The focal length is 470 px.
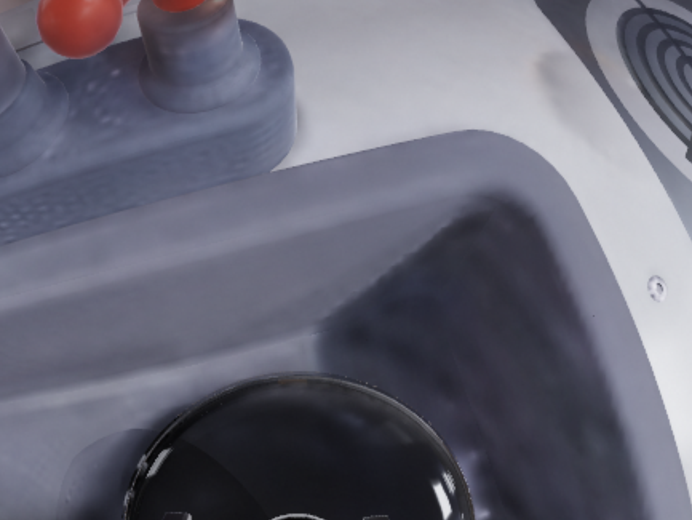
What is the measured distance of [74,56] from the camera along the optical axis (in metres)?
0.05

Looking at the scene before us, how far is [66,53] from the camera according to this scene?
0.05 meters

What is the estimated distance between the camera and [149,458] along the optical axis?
0.13 m

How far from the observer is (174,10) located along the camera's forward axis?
2.81 inches

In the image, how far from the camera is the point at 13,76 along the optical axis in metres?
0.07
